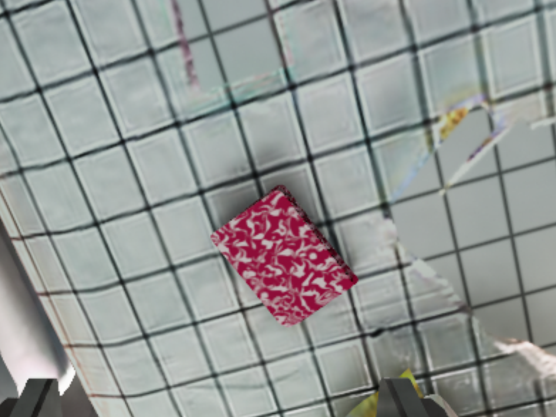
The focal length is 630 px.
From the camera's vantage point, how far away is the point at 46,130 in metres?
0.408

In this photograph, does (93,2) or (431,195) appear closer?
(93,2)

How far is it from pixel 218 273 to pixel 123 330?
0.283 feet

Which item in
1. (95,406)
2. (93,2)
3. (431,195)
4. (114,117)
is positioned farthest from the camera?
(95,406)

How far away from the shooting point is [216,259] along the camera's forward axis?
448mm

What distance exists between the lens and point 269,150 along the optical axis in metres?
0.423

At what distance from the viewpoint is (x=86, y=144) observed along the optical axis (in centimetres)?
41.3

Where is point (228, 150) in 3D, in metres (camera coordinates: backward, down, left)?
(-0.421, -0.039, 0.033)

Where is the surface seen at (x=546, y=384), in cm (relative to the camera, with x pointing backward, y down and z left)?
(-50.2, 13.6, -20.5)

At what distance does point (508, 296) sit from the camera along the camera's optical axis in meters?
0.473

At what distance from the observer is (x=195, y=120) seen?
0.413 metres

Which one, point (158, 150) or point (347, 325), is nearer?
point (158, 150)

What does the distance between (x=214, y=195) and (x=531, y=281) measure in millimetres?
235

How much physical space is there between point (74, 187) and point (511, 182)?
29.5cm

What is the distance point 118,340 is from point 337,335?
0.165 meters

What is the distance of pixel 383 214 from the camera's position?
0.444 m

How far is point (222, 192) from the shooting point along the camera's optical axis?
0.431 metres

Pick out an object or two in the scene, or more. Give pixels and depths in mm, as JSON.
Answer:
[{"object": "crimson patterned block", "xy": [265, 258], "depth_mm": 431}]
